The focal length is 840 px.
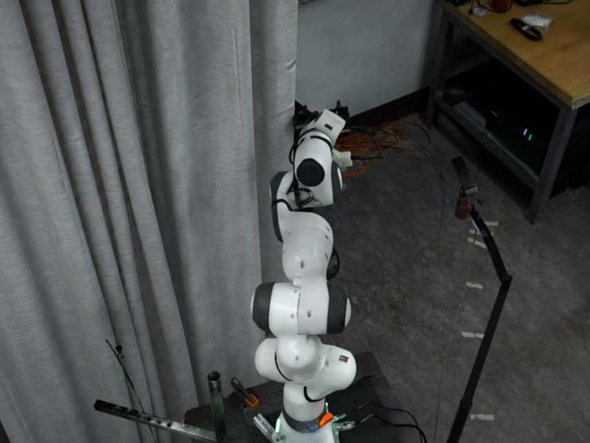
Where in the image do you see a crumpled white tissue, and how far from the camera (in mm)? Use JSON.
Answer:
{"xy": [528, 20], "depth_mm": 3799}

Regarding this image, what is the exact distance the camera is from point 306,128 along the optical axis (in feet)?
6.95

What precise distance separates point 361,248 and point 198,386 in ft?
4.26

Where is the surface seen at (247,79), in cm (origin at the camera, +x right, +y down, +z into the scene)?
(-11.4, -34.4, 203.4)

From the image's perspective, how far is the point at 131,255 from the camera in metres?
2.19

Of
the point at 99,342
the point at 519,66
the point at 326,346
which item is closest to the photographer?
the point at 326,346

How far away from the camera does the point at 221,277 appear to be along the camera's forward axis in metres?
2.57

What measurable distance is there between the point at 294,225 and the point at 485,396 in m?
1.84

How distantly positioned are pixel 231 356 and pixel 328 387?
2.697ft

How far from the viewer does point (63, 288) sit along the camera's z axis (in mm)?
2173

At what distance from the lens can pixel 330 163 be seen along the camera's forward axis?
6.807ft

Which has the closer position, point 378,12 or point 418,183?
point 378,12

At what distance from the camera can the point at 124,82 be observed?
183.2 centimetres

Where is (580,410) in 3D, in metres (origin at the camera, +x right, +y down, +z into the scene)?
(1.155, 0.765, 3.377)

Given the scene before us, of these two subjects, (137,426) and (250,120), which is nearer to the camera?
(250,120)

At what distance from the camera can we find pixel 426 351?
139.65 inches

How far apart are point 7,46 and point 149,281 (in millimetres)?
945

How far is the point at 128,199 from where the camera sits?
2.17m
